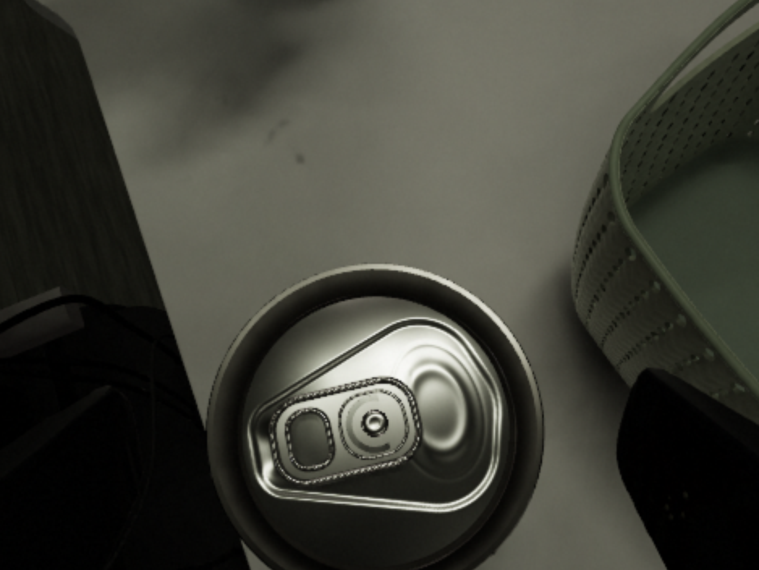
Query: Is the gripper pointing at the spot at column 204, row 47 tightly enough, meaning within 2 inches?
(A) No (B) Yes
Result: A
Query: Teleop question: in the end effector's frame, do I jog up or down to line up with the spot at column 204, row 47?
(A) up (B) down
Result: A
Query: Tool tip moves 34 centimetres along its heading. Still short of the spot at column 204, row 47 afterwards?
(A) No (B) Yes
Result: A
